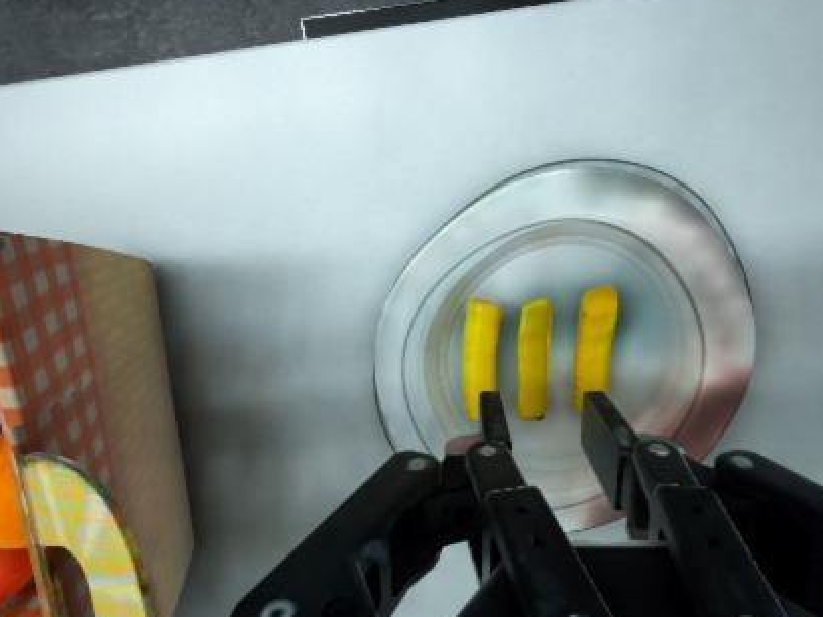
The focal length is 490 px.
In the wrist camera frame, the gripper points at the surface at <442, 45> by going up.
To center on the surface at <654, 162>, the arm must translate right.
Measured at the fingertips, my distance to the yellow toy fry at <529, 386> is thirty-seven millimetres.
